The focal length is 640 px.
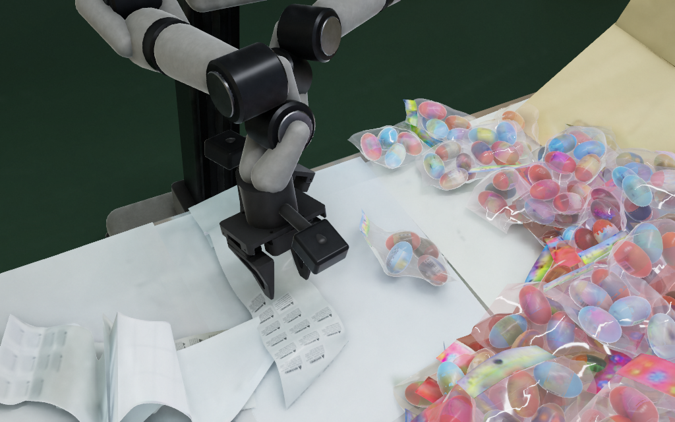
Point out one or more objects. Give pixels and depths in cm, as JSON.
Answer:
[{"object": "toy", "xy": [540, 177], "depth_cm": 86.5}]

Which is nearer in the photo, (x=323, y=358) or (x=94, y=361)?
(x=94, y=361)

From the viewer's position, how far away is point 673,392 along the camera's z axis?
1.779 ft

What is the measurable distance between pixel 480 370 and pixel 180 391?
298 millimetres

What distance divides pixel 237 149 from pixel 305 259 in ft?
0.540

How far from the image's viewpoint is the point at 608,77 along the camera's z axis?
1.015 m

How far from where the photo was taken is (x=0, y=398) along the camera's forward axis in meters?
0.652

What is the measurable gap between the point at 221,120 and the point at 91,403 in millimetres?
737

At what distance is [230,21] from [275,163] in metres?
0.592

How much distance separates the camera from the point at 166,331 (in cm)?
67.8

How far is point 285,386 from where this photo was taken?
0.690m

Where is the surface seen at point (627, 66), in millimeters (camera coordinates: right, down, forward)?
(456, -226, 1005)

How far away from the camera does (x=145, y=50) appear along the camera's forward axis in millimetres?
712

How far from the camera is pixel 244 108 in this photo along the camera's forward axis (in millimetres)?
591

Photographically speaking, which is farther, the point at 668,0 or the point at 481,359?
the point at 668,0

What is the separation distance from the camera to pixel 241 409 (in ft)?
2.259

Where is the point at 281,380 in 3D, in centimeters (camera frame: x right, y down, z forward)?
(-6.1, 18.2, 68.9)

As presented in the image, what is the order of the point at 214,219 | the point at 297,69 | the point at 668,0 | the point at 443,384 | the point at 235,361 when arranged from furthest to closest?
the point at 668,0
the point at 214,219
the point at 297,69
the point at 235,361
the point at 443,384
